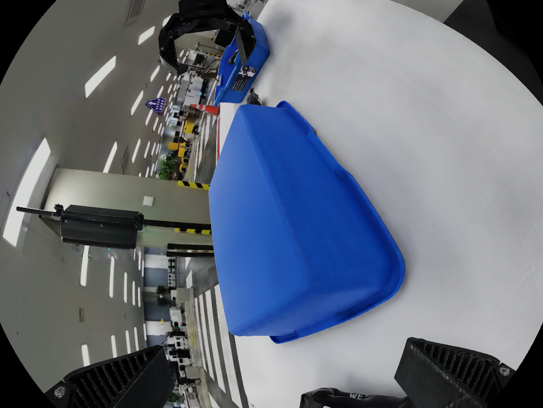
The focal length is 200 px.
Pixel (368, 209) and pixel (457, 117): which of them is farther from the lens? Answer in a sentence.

My answer is pixel (368, 209).

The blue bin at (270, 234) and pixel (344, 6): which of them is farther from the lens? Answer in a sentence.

My answer is pixel (344, 6).

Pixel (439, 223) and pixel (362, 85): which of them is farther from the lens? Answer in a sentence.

My answer is pixel (362, 85).

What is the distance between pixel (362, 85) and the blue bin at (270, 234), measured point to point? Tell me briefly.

Somewhere around 18.0 cm.

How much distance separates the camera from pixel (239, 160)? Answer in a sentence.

That's 23.8 cm.

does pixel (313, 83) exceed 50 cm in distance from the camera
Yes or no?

no

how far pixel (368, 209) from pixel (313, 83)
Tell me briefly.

Close to 20.1 cm.

